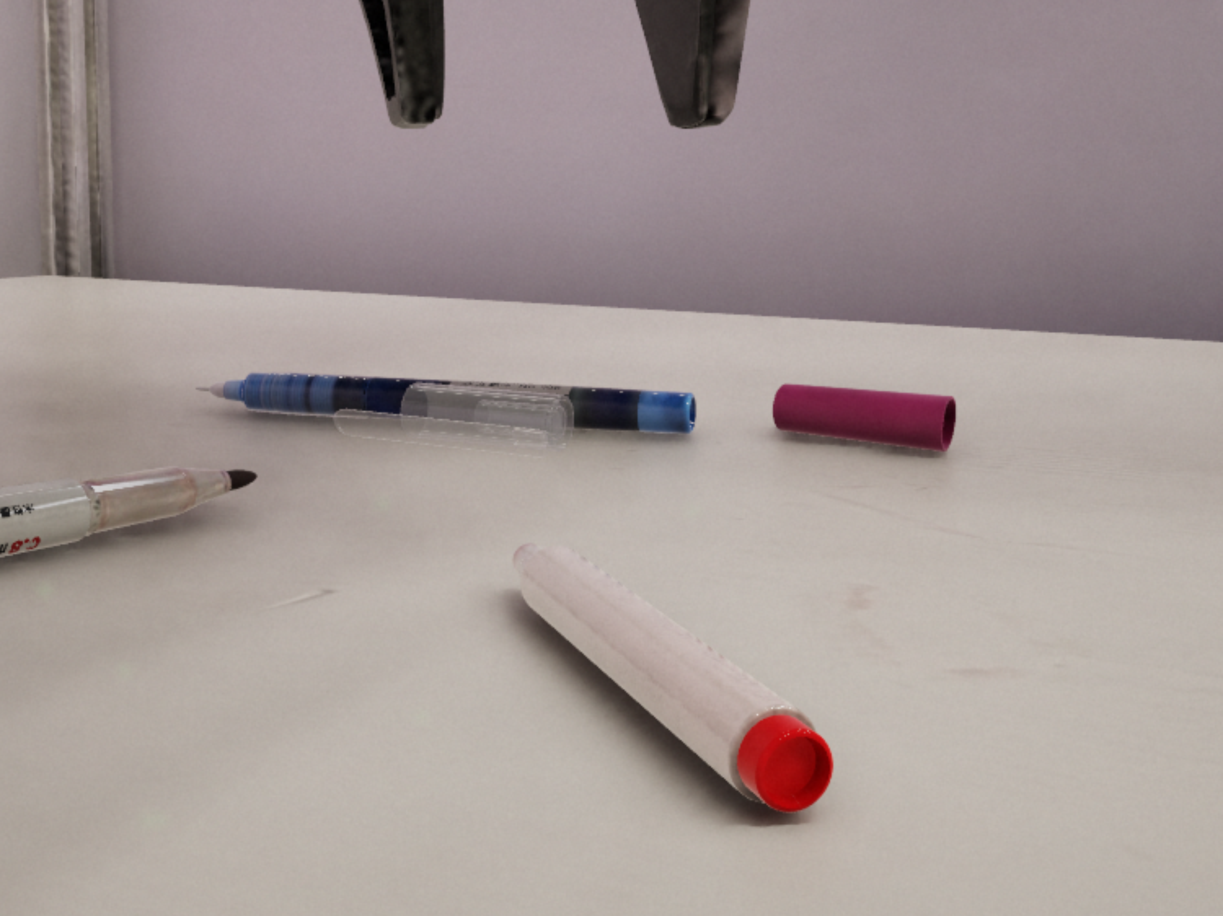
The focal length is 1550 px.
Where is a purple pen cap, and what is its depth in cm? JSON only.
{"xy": [936, 432], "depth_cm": 33.1}
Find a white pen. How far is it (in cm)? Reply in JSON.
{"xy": [732, 732], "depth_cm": 14.6}
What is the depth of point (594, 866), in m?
0.134
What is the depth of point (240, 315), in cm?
63.4
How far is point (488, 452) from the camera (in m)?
0.332
